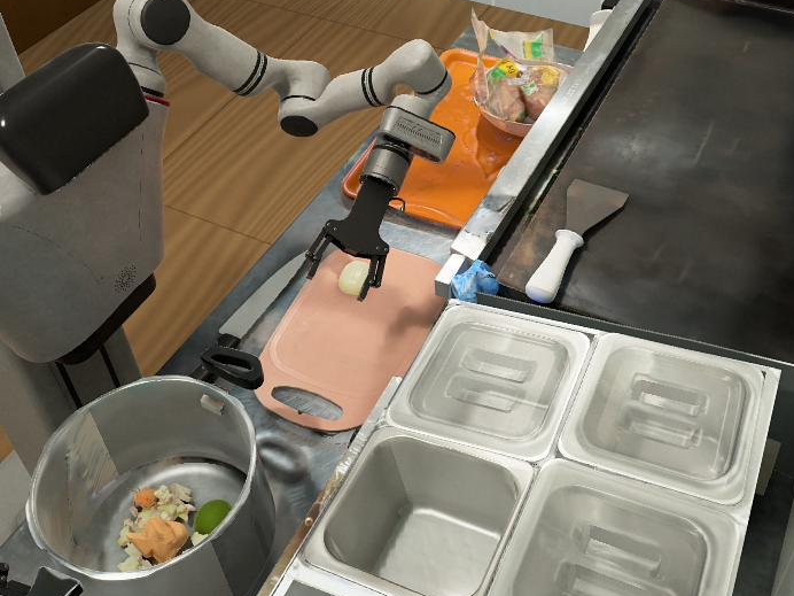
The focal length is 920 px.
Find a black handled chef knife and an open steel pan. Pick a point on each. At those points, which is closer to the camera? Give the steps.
Black handled chef knife: at (278, 283), depth ≈ 144.3 cm
Open steel pan: at (399, 494), depth ≈ 94.9 cm
Depths: 94.9 < 144.3
Closer to the camera: open steel pan
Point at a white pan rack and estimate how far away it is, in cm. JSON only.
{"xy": [301, 587], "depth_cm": 86.0}
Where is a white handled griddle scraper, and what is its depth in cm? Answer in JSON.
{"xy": [583, 214], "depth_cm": 120.5}
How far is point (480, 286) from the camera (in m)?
1.103
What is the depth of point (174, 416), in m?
1.150
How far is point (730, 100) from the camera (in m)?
1.399
